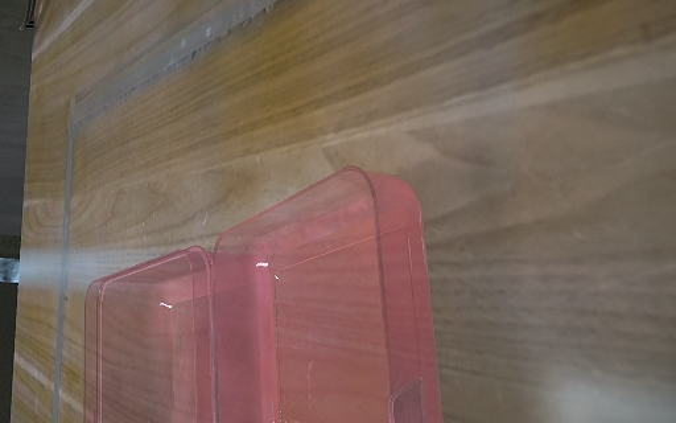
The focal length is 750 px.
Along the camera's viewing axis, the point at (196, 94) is 17 in out.
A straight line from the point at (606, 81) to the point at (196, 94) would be 11 in long.
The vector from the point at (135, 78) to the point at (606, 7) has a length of 16 in.
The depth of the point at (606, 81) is 7 in.
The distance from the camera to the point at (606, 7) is 7 in.
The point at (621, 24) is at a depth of 7 in.
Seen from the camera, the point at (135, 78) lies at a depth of 21 in.
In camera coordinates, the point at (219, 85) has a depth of 16 in.
